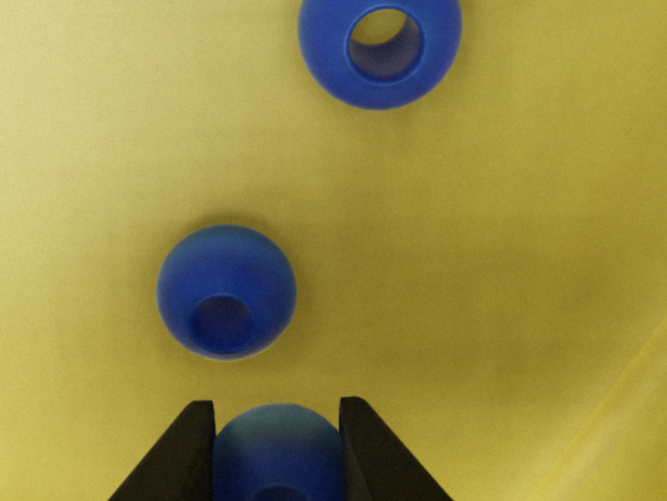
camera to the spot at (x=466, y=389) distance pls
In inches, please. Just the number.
5.3
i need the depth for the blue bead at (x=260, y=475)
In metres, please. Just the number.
0.103
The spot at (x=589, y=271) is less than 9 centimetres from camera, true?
Nope.
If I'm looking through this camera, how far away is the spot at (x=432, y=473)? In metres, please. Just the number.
0.144
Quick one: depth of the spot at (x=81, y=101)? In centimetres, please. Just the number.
11.0
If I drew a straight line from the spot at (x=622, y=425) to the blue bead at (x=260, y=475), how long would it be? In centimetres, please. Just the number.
6.6
